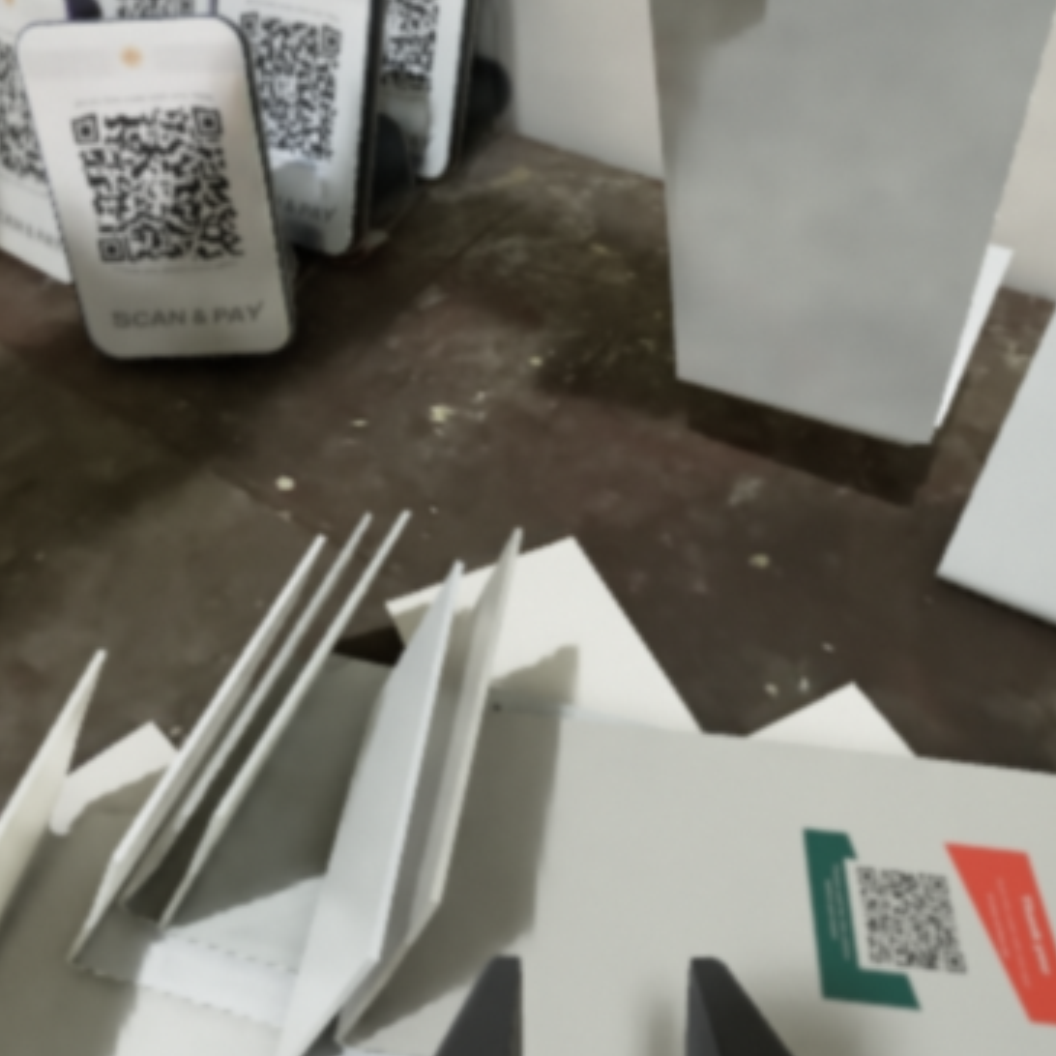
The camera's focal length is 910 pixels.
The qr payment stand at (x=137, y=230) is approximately 10.3 centimetres in width.
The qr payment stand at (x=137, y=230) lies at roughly 42.4 centimetres from the camera.
